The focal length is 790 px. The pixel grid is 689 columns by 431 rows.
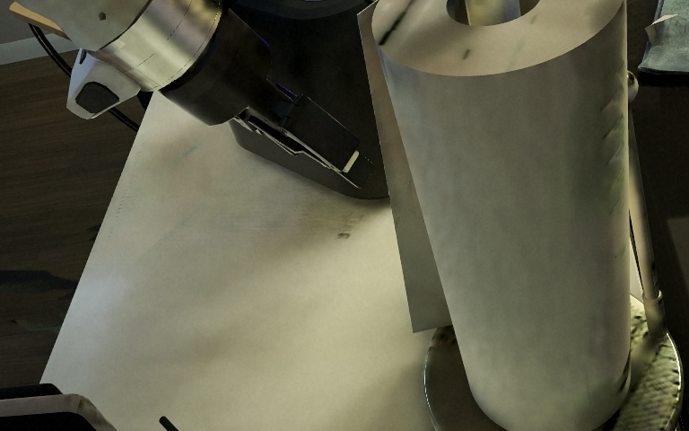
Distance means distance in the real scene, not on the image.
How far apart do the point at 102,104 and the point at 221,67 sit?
8.9 centimetres

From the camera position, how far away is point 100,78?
510mm

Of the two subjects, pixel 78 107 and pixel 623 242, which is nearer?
pixel 623 242

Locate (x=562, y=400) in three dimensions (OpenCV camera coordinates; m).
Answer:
(0.126, 0.106, 0.453)

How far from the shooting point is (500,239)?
361 millimetres

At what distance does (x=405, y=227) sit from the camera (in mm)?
472

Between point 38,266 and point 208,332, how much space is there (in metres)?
1.74

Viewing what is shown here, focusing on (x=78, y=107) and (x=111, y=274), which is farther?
(x=111, y=274)

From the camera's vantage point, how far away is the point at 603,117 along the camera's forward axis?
325mm

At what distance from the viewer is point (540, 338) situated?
0.41m

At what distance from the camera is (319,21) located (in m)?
0.57

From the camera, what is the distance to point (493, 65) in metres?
0.30

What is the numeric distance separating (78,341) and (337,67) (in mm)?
323

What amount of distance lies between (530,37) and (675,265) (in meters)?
0.33

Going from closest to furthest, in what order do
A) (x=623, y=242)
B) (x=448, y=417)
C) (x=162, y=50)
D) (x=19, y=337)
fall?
1. (x=623, y=242)
2. (x=162, y=50)
3. (x=448, y=417)
4. (x=19, y=337)

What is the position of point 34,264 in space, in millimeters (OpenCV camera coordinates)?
(-877, 138, 2221)

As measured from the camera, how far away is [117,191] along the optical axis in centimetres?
80.8

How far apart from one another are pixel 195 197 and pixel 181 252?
0.07 meters

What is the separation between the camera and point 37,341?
2.00 m

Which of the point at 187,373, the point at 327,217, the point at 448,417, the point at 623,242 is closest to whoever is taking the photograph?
the point at 623,242

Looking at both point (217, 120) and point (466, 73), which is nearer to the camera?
point (466, 73)

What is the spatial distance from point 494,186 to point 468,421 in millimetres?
227

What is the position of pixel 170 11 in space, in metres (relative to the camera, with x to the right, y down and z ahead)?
(-0.105, -0.123, 0.474)
